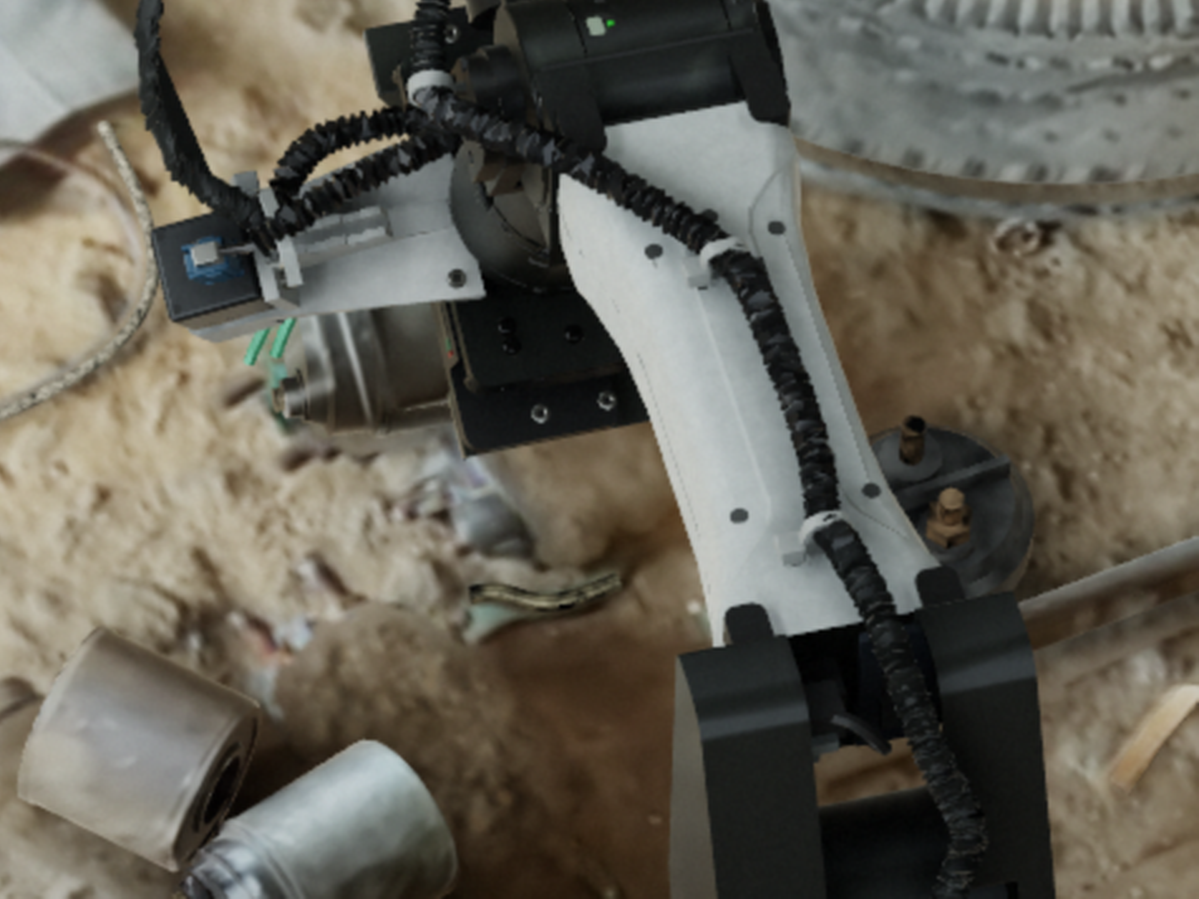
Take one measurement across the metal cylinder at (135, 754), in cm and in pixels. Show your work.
Actual size ≈ 5.6 cm
Opposite edges: (97, 833), (181, 664)
Size in pixels = √((181 − 97)² + (833 − 664)²) = 189 px
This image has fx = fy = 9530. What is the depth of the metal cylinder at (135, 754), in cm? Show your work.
Distance from the camera = focal length × actual size ÷ size in pixels = 9530 × 5.6 ÷ 189 = 282.4 cm
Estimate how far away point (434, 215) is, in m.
2.778
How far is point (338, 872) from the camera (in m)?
2.788
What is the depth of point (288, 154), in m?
2.766
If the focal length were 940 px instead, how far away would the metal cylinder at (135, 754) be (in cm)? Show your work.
Distance from the camera = focal length × actual size ÷ size in pixels = 940 × 5.6 ÷ 189 = 27.9 cm
